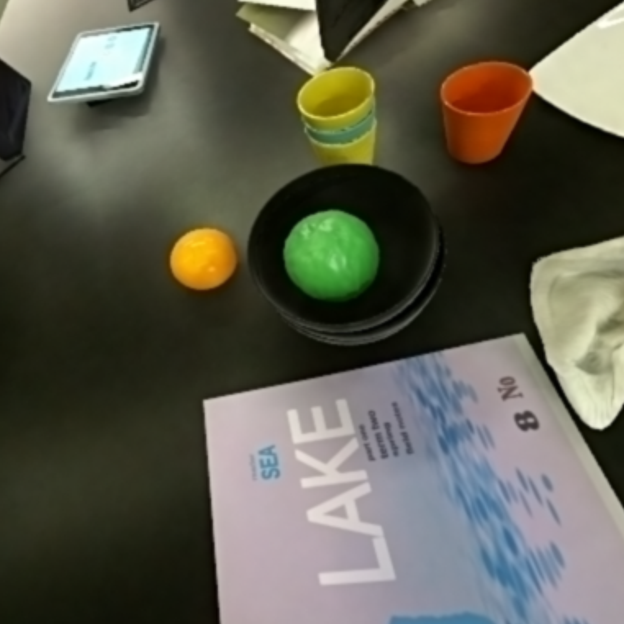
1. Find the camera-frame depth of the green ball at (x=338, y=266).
12.1 inches
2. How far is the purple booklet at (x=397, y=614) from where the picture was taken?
12.8 inches
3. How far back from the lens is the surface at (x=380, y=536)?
13.5 inches
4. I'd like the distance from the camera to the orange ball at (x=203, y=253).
15.6 inches
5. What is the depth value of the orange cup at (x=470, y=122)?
14.7 inches
